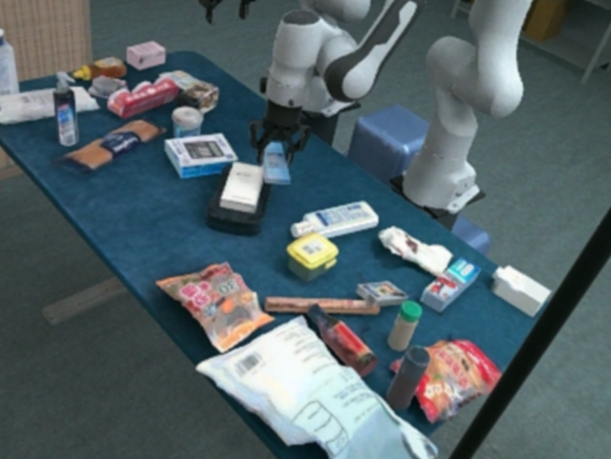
Operator: Are the camera and the spaghetti pack seen at (100, 158) separated by more than 0.62 m? True or false?
Robot: true
Operator: Determine whether the spot at (106, 97) or the spot at (299, 349) is closer to the camera.
Robot: the spot at (299, 349)
Operator: Report the point-to-point distance between the spaghetti pack seen at (100, 158) and the white plastic bag seen at (295, 363). A rough figure will do.
Robot: approximately 0.7 m
